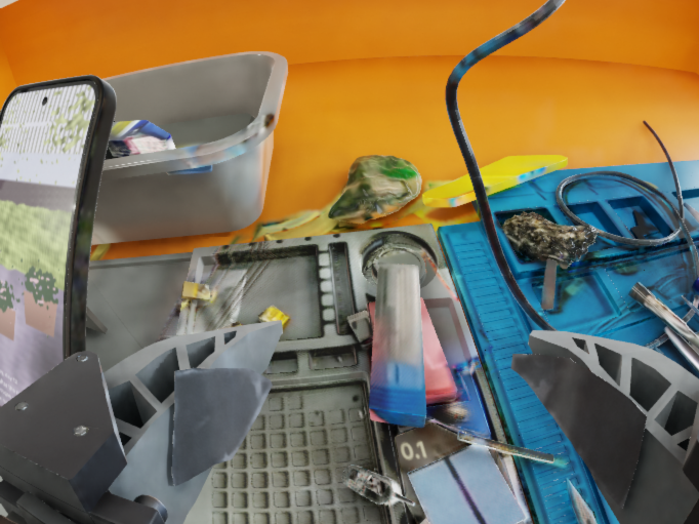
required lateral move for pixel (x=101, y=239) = left
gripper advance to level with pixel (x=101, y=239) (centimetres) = 8.4
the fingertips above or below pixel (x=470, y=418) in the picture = above
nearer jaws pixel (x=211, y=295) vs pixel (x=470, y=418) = pixel (x=470, y=418)
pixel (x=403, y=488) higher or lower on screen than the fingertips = lower
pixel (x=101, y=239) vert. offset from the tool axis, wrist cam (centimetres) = 1.2 up
